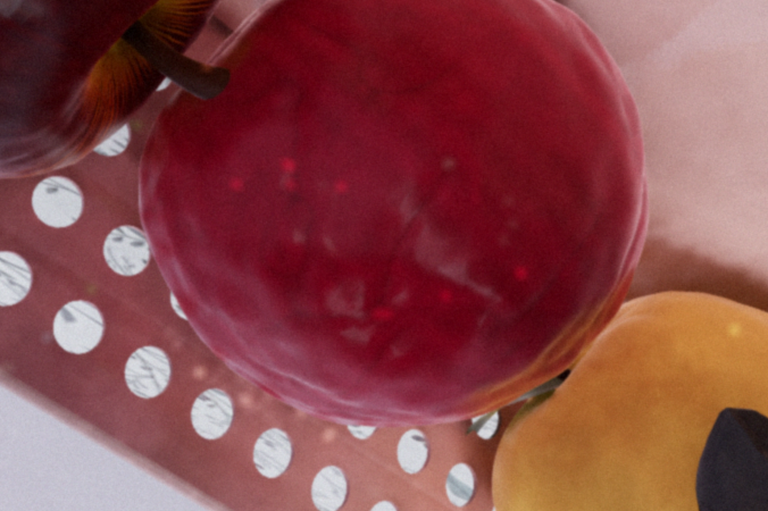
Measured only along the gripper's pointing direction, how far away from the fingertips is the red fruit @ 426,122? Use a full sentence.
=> To be level with the red fruit @ 426,122, the gripper must still advance 1.6 centimetres.
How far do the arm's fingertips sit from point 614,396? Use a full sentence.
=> The gap from the gripper tips to point 614,396 is around 6.9 centimetres.
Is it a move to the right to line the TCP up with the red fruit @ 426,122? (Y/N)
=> Y
